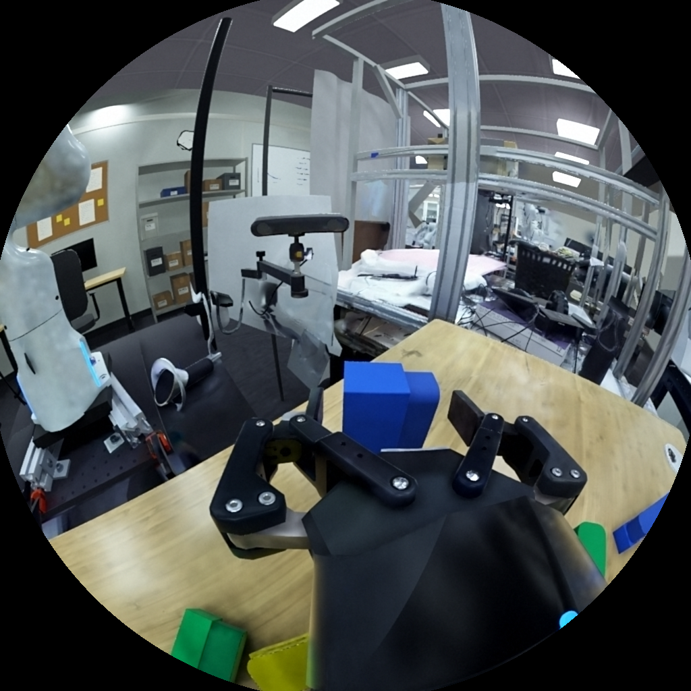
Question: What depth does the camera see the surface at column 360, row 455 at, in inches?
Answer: 3.2 inches

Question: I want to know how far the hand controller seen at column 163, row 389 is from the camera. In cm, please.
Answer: 33.7 centimeters

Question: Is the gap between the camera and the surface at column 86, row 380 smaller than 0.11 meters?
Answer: Nope

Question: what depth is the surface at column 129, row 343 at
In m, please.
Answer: 0.477 meters

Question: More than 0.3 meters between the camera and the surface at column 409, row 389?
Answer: Nope

